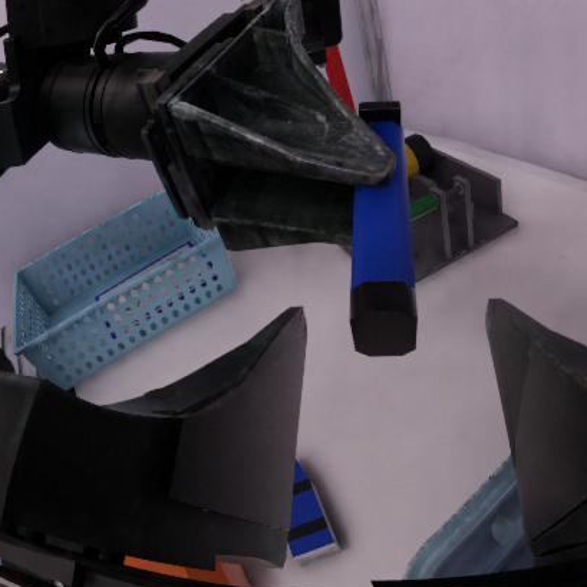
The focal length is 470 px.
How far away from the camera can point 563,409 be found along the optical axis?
7.7 centimetres

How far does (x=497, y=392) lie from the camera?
0.371 metres

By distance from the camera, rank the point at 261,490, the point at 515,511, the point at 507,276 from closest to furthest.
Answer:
the point at 261,490, the point at 515,511, the point at 507,276

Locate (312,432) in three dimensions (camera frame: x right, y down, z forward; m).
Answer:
(0.013, 0.123, 0.402)

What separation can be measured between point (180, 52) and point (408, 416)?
1.074 ft

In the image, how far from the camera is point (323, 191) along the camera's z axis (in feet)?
0.603

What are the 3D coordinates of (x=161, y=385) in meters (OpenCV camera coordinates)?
(-0.147, 0.102, 0.498)

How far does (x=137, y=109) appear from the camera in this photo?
0.196 m

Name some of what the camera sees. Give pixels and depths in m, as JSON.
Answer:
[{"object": "blue basket", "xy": [79, 343], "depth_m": 0.507}]

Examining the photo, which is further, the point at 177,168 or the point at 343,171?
the point at 177,168

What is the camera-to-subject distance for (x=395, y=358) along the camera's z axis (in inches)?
17.24

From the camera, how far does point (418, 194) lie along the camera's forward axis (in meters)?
0.615

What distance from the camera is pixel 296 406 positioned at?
0.447ft

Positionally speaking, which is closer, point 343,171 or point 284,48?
point 343,171

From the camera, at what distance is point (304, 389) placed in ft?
1.448

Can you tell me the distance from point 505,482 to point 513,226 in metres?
0.408

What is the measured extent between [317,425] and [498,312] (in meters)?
0.304

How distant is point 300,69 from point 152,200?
550 mm
